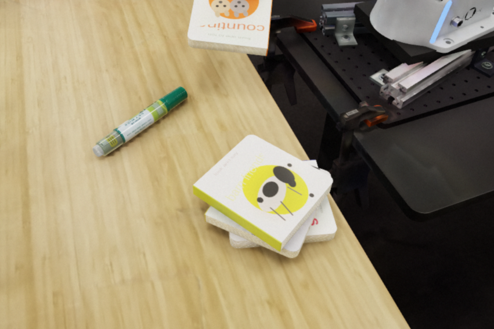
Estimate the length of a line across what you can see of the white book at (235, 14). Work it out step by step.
Physical size: about 8.9 cm
Endpoints: (192, 10), (270, 18)
Apparent size = sqrt((270 - 192)^2 + (18 - 10)^2) = 78 px
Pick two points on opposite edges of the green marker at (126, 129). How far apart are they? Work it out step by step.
Physical size: about 9.9 cm
Endpoints: (94, 153), (164, 104)
Apparent size = sqrt((164 - 94)^2 + (153 - 104)^2) = 85 px
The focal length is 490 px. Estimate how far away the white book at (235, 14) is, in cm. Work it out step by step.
Depth = focal length * physical size / apparent size = 490 * 8.9 / 78 = 55.9 cm
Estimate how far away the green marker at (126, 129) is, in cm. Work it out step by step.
Depth = focal length * physical size / apparent size = 490 * 9.9 / 85 = 57.1 cm
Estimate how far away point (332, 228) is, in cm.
45.1
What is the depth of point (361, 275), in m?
0.431
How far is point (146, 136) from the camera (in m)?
0.559
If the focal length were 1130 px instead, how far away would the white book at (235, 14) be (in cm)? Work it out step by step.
Depth = focal length * physical size / apparent size = 1130 * 8.9 / 78 = 128.9 cm
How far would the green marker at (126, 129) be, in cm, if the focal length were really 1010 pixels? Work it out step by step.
Depth = focal length * physical size / apparent size = 1010 * 9.9 / 85 = 117.6 cm
